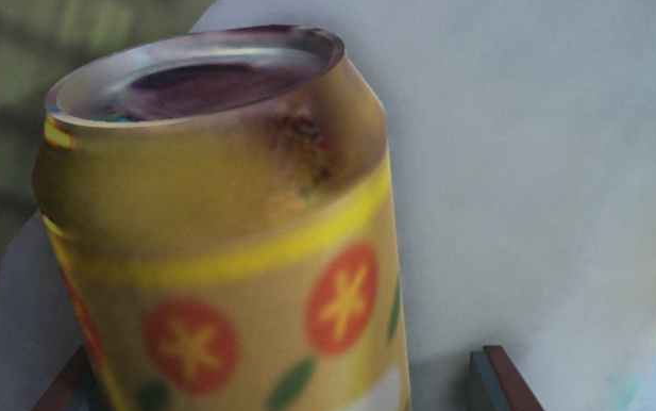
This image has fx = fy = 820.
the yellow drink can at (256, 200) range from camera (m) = 0.126
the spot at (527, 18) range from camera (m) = 0.161
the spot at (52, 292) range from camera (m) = 0.194
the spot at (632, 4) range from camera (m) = 0.158
